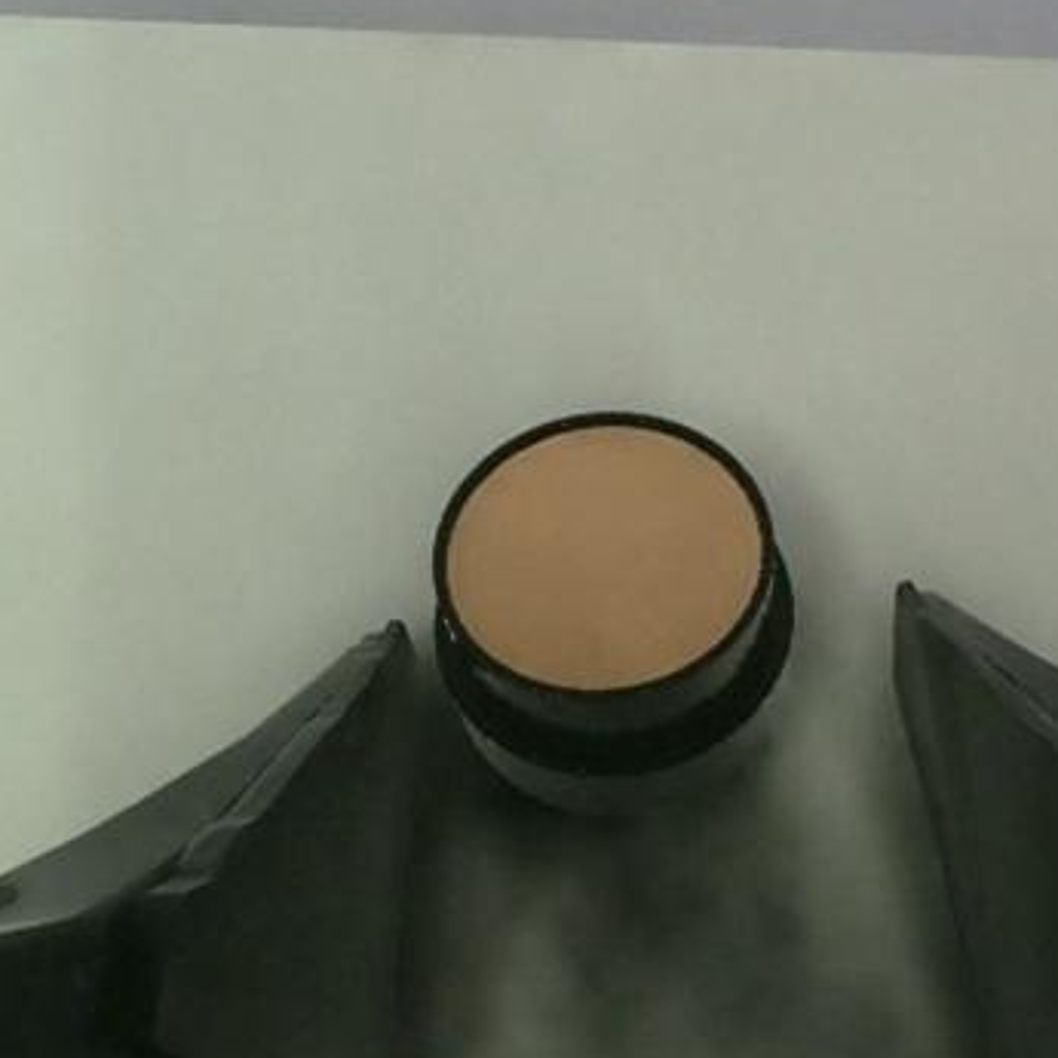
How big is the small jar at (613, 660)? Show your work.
Physical size ≈ 5.0 cm
Opposite edges: (613, 410), (613, 814)
Size in pixels = 814 − 410 = 404 px
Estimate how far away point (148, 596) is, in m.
0.168
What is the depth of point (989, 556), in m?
0.164
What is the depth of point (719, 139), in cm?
21.3
